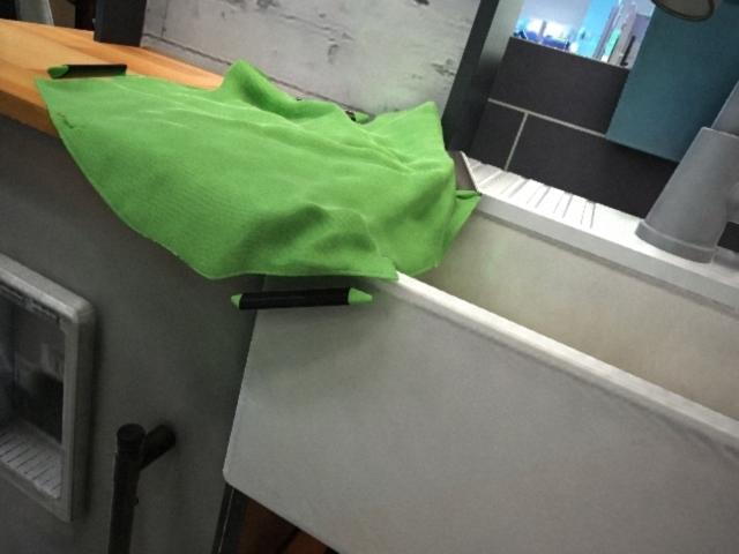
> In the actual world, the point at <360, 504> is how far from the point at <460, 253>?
18.1 cm
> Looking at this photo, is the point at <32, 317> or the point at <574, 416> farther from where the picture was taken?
The point at <32, 317>
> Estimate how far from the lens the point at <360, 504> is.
24.5 cm
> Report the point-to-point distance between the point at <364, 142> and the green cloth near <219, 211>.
12.5 cm
